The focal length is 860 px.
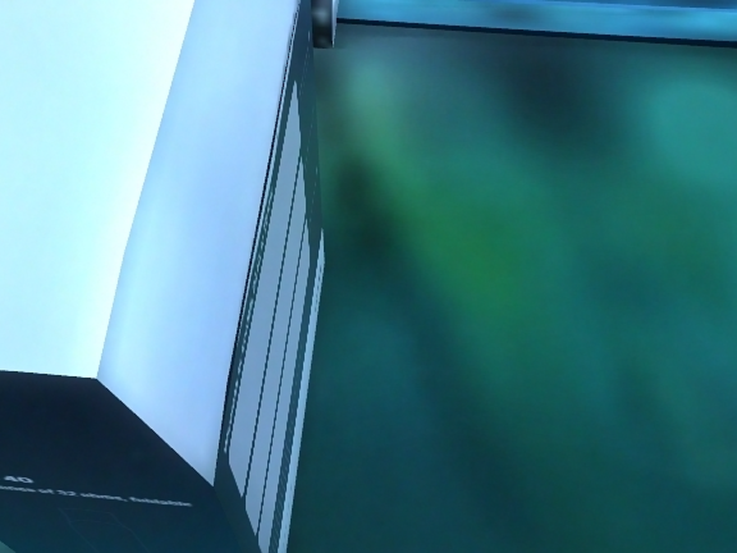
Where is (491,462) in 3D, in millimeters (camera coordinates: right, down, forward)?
(70, 105, 488)

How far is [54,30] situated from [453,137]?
1.325 ft

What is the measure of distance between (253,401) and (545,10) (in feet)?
1.588

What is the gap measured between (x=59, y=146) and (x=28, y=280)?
0.132 feet

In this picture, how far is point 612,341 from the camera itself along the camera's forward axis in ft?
1.741

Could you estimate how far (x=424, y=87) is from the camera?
0.639m

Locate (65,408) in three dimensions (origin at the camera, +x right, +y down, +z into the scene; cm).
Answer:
(-7.1, 3.1, 20.0)

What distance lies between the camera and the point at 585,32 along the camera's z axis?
664mm

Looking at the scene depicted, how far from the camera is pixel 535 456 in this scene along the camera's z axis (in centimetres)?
49.1

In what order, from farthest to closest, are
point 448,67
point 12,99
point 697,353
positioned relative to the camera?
point 448,67, point 697,353, point 12,99

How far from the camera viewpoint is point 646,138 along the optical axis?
61.7 cm

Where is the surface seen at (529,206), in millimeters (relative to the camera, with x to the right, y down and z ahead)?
(108, -47, 583)

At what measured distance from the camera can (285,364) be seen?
39.1 cm

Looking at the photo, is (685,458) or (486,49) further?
(486,49)

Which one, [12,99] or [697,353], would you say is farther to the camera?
[697,353]

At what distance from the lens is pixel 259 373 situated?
0.311 meters

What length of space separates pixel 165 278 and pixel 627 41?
1.787 feet

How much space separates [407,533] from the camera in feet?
1.530

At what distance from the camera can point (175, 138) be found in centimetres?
23.0

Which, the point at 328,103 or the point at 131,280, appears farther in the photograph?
the point at 328,103

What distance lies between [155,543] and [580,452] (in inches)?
10.68

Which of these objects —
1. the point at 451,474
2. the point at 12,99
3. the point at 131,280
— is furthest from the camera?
the point at 451,474

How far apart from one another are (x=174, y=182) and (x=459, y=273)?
345 mm
